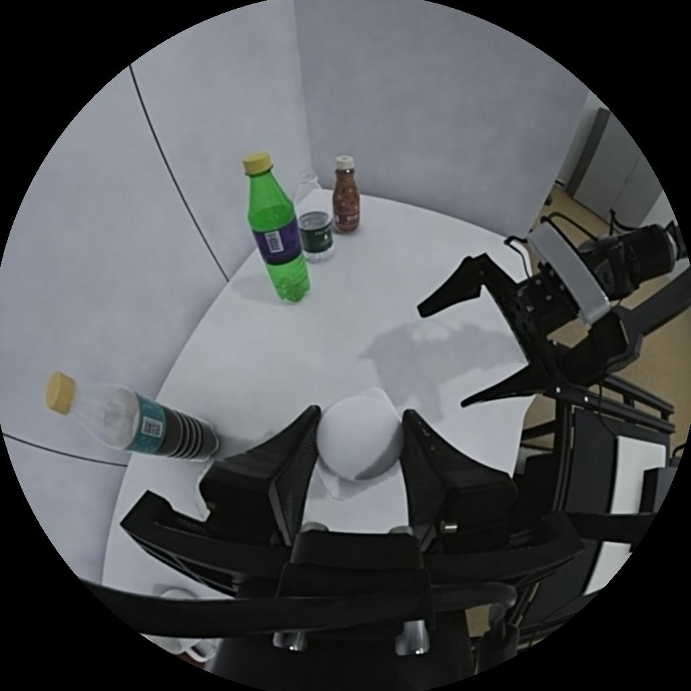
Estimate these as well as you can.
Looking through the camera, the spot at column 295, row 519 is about seven centimetres away.
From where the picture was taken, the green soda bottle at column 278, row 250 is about twenty-nine centimetres away.
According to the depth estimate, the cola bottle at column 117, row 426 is thirteen centimetres from the camera.
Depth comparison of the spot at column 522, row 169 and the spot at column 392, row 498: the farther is the spot at column 522, row 169.
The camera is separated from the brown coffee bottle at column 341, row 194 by forty centimetres.
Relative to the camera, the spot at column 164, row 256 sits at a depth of twenty-seven centimetres.
